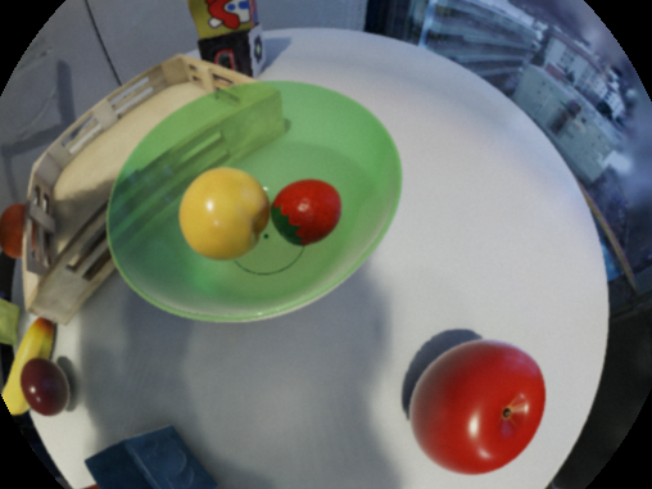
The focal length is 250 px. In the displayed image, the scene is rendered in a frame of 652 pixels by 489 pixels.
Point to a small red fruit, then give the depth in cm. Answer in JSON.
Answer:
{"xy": [308, 205], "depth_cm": 14.0}

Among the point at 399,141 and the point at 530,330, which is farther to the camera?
the point at 399,141

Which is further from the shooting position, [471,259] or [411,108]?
[411,108]

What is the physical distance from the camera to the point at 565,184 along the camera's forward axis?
0.769ft

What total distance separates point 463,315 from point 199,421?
7.90 inches

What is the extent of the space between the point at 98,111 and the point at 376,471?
1.707 ft

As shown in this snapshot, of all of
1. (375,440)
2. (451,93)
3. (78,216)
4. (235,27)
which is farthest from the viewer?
(451,93)

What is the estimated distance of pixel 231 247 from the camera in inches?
5.22

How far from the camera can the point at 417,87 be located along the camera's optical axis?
29.6 cm

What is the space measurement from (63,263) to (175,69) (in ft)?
1.086

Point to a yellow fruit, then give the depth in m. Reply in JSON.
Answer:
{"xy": [234, 225], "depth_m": 0.127}

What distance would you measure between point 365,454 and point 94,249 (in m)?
0.245

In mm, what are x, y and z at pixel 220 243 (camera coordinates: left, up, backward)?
(59, 1, -128)

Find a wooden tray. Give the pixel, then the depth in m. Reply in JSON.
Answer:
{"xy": [75, 175], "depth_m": 0.209}

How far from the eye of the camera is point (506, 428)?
0.213 ft

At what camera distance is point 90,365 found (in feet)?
0.399

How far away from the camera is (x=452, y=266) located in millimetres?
174

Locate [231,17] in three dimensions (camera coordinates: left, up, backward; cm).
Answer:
(11.8, 28.7, -19.9)

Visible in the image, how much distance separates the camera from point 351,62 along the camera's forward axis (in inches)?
12.82

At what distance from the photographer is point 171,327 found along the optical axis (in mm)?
146
